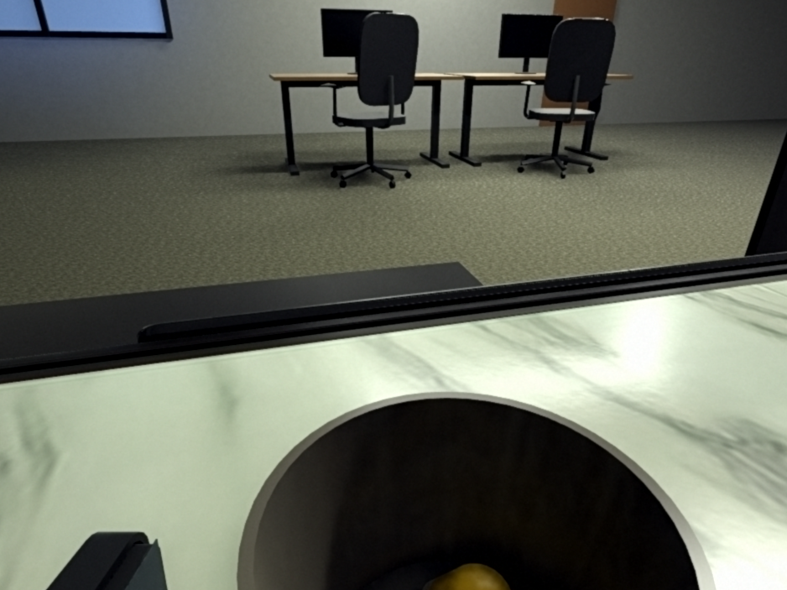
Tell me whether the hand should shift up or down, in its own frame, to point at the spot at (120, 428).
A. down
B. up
A. down
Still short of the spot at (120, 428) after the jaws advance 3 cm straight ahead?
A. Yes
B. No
A. Yes
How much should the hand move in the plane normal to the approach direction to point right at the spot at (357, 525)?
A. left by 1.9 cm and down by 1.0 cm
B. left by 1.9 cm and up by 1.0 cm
A. left by 1.9 cm and down by 1.0 cm
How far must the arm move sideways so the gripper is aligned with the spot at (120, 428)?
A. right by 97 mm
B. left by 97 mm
B. left by 97 mm
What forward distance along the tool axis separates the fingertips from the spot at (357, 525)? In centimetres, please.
2.0 cm
